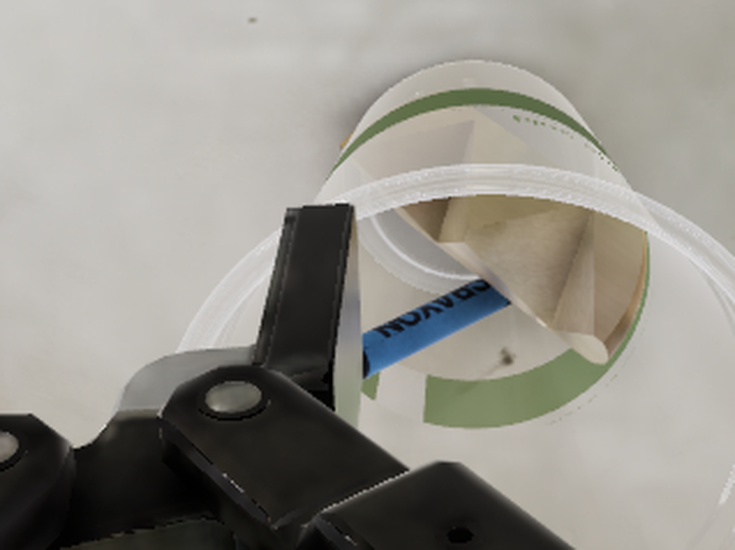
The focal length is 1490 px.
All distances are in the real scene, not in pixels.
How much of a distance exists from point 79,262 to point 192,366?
0.199m

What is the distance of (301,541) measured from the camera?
0.329 ft

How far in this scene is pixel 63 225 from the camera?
1.058ft

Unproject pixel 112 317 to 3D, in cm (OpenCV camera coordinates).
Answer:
(-5.7, 0.9, 33.2)

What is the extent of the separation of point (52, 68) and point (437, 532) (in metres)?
0.231

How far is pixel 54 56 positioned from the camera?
305 millimetres

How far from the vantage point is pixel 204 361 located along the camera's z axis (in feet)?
0.439

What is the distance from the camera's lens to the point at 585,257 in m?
0.272

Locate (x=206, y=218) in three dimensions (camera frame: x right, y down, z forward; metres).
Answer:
(-0.034, -0.012, 0.320)

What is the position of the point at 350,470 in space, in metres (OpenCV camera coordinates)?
(-0.001, 0.014, 0.108)

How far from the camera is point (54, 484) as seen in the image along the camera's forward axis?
0.111 metres

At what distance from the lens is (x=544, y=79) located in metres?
0.303

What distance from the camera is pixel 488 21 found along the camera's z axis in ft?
0.976

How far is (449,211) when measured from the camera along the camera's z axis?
29.8cm
